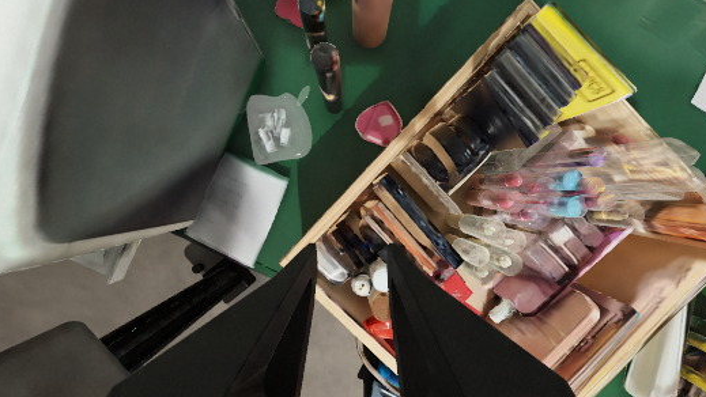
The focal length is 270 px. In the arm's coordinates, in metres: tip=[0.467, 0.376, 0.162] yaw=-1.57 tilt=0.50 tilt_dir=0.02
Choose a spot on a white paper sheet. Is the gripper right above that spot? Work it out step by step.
White paper sheet: pixel (241, 207)
Where the gripper would land: (355, 215)
Error right in the picture ≈ -0.122 m
Error up in the picture ≈ 0.007 m
Picture right, in the arm's axes = (cos(yaw), sin(yaw)) = (cos(-1.57), sin(-1.57)) = (0.001, -1.000)
Picture up, in the arm's axes = (-sin(yaw), cos(yaw)) = (1.000, 0.001)
Move = error right × picture right + error up × picture up = -0.122 × (0.001, -1.000) + 0.007 × (1.000, 0.001) = (0.007, 0.122) m
Goal = tip + move = (0.467, 0.376) + (0.007, 0.122) = (0.474, 0.498) m
Length of the move = √(0.007² + 0.122²) = 0.122 m
Lined up (within 0.02 m)? 0.122 ≥ 0.02, so no
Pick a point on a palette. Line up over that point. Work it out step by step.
Palette: pixel (397, 199)
Where the gripper would land: (355, 215)
Error right in the picture ≈ 0.031 m
Error up in the picture ≈ 0.021 m
Picture right, in the arm's axes = (cos(yaw), sin(yaw)) = (cos(-1.57), sin(-1.57)) = (0.001, -1.000)
Picture up, in the arm's axes = (-sin(yaw), cos(yaw)) = (1.000, 0.001)
Move = error right × picture right + error up × picture up = 0.031 × (0.001, -1.000) + 0.021 × (1.000, 0.001) = (0.021, -0.031) m
Goal = tip + move = (0.467, 0.376) + (0.021, -0.031) = (0.488, 0.345) m
Length of the move = √(0.021² + (-0.031)²) = 0.037 m
Lined up to begin with (within 0.02 m)? 0.037 ≥ 0.02, so no
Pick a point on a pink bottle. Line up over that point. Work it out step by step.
Pink bottle: pixel (372, 15)
Where the gripper would land: (355, 215)
Error right in the picture ≈ 0.012 m
Error up in the picture ≈ 0.177 m
Picture right, in the arm's axes = (cos(yaw), sin(yaw)) = (cos(-1.57), sin(-1.57)) = (0.001, -1.000)
Picture up, in the arm's axes = (-sin(yaw), cos(yaw)) = (1.000, 0.001)
Move = error right × picture right + error up × picture up = 0.012 × (0.001, -1.000) + 0.177 × (1.000, 0.001) = (0.177, -0.012) m
Goal = tip + move = (0.467, 0.376) + (0.177, -0.012) = (0.644, 0.364) m
Length of the move = √(0.177² + (-0.012)²) = 0.177 m
Lined up to begin with (within 0.02 m)? 0.177 ≥ 0.02, so no
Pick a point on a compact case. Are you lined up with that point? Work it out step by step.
Compact case: pixel (509, 98)
Where the gripper would land: (355, 215)
Error right in the picture ≈ 0.099 m
Error up in the picture ≈ 0.088 m
Picture right, in the arm's axes = (cos(yaw), sin(yaw)) = (cos(-1.57), sin(-1.57)) = (0.001, -1.000)
Picture up, in the arm's axes = (-sin(yaw), cos(yaw)) = (1.000, 0.001)
Move = error right × picture right + error up × picture up = 0.099 × (0.001, -1.000) + 0.088 × (1.000, 0.001) = (0.088, -0.099) m
Goal = tip + move = (0.467, 0.376) + (0.088, -0.099) = (0.555, 0.277) m
Length of the move = √(0.088² + (-0.099)²) = 0.132 m
Lined up (within 0.02 m)? 0.132 ≥ 0.02, so no
